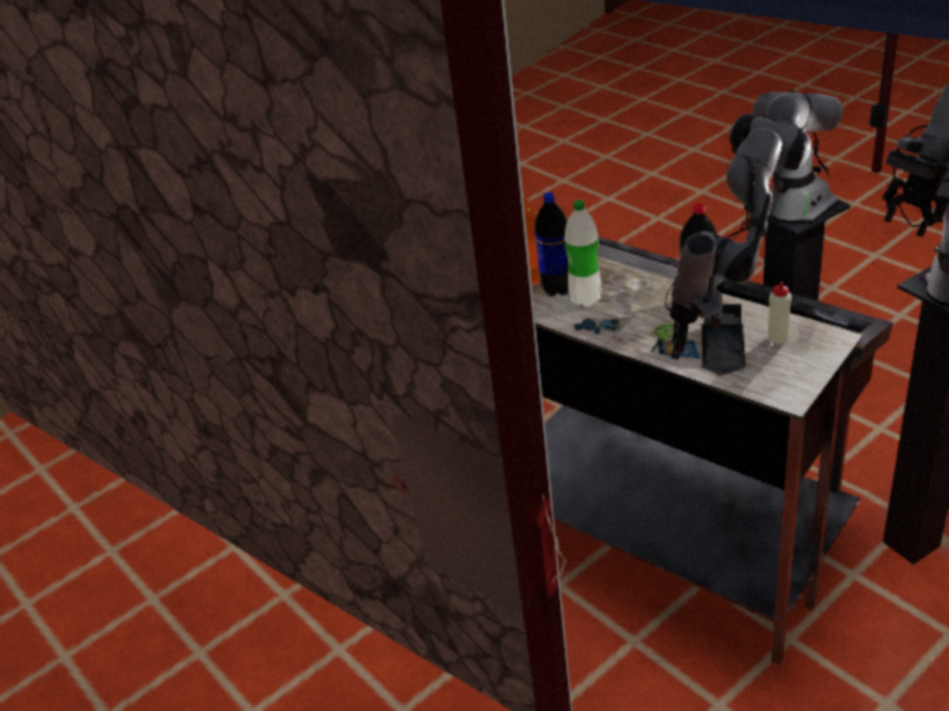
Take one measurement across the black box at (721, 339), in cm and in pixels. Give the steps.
Actual span ≈ 11.0 cm
Endpoints: (701, 339), (744, 339)
Span in pixels = 744 − 701 = 43 px
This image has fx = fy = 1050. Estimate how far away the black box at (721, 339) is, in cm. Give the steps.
Depth = focal length × actual span ÷ span in pixels = 1050 × 11.0 ÷ 43 = 268.6 cm
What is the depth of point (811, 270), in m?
3.456
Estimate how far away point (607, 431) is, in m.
3.948
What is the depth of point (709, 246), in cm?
261.7
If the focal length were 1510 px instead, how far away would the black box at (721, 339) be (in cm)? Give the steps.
Depth = focal length × actual span ÷ span in pixels = 1510 × 11.0 ÷ 43 = 386.3 cm
